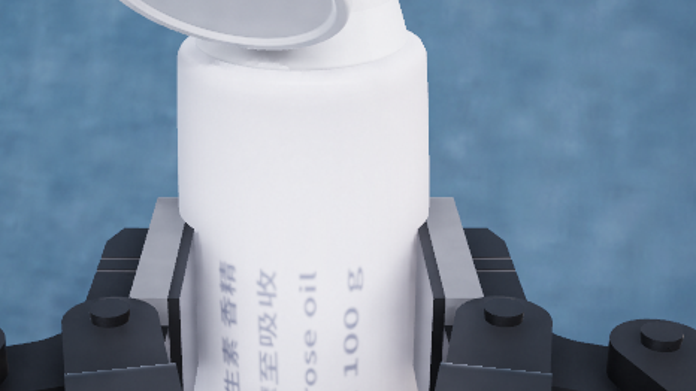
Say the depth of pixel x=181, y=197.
19.0 cm
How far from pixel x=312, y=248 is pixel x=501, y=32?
22.4 cm
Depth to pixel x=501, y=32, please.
39.2 cm
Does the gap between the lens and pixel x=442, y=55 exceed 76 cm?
nope
